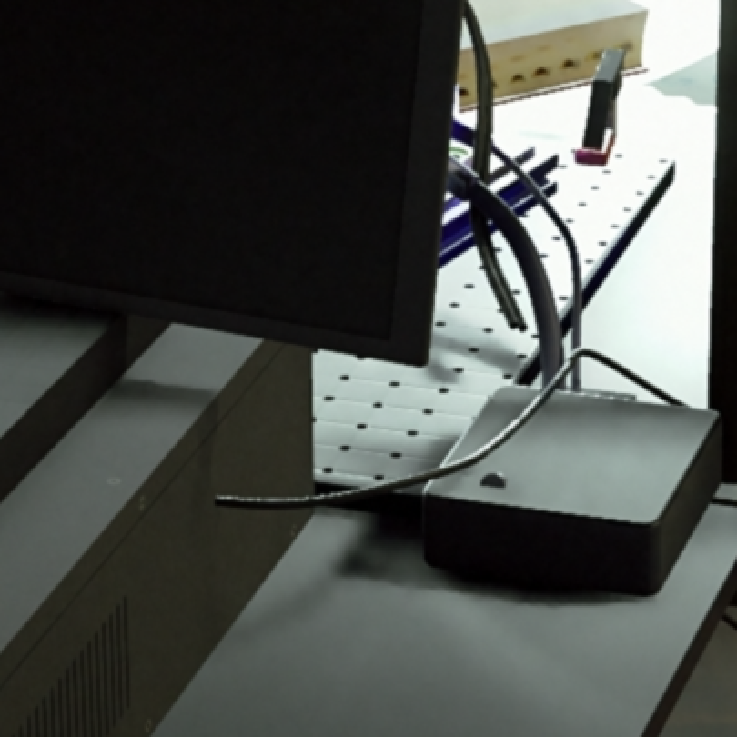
**Check: the spot at pixel <563, 601> nearer than 400 centimeters to camera? Reply YES or NO.**
YES

**How much further from the lens than the spot at pixel <297, 428> is the spot at pixel <736, 723>? [centimeters]**
156 centimeters

**camera to the spot at pixel <130, 694> distance pls
[centimeters]**
169 centimeters

**Estimate the real-world distance between the spot at pixel <130, 694> and the spot at pixel <297, 428>. [centimeters]**
22 centimeters

**How far into the scene is the spot at pixel <2, 290>, counting from the camera? [centimeters]**
178 centimeters

**Checking: how far is the spot at pixel <395, 510> from my camera right now? [centimeters]**
190 centimeters

